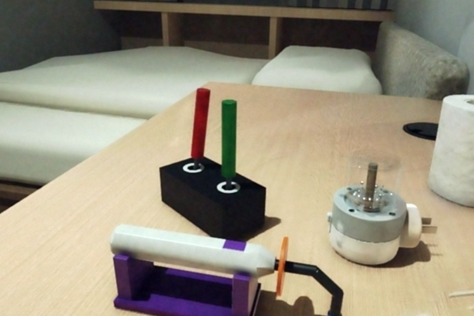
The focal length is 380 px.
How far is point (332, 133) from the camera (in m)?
0.58
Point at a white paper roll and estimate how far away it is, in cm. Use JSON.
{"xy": [469, 154], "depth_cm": 37.4}
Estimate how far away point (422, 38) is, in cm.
112.5
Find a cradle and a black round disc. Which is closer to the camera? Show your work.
Cradle: pixel (196, 297), depth: about 25.6 cm
Black round disc: pixel (430, 132), depth: about 58.7 cm
Depths: 25.6 < 58.7
Closer: cradle
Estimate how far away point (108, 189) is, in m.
0.40
